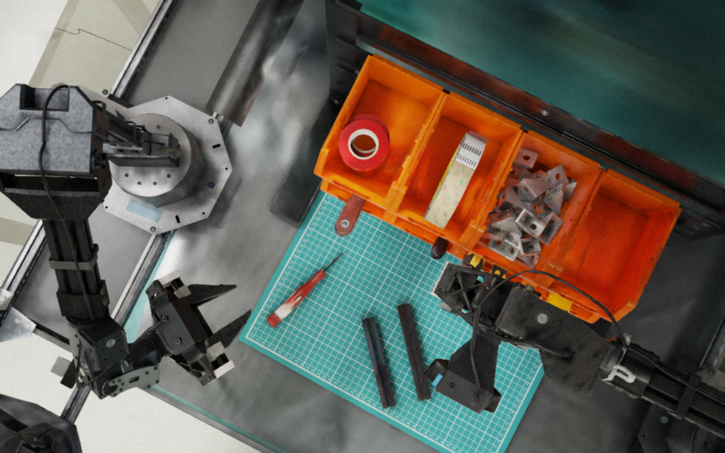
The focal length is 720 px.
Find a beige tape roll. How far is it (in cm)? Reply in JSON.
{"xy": [467, 155], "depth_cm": 82.5}
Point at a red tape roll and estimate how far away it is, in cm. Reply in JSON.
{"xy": [355, 160], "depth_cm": 86.1}
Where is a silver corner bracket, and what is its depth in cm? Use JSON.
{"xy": [508, 217], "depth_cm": 88.0}
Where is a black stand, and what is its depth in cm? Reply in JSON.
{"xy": [705, 222], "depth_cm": 87.6}
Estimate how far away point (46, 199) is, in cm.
70.4
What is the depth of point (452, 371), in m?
0.790
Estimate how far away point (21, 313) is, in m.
1.129
